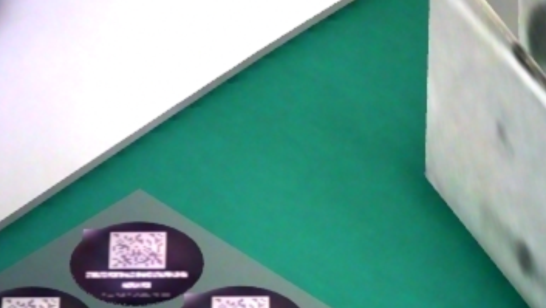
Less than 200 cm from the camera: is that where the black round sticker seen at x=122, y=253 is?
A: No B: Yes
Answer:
B: Yes
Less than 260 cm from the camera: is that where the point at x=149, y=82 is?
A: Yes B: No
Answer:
A: Yes
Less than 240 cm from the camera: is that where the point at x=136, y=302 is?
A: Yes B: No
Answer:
A: Yes
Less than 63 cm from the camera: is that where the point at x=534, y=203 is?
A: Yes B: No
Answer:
B: No
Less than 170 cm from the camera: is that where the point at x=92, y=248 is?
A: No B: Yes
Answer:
B: Yes
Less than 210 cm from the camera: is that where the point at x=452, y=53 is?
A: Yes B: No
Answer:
A: Yes
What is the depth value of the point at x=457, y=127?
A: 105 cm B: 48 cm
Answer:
A: 105 cm
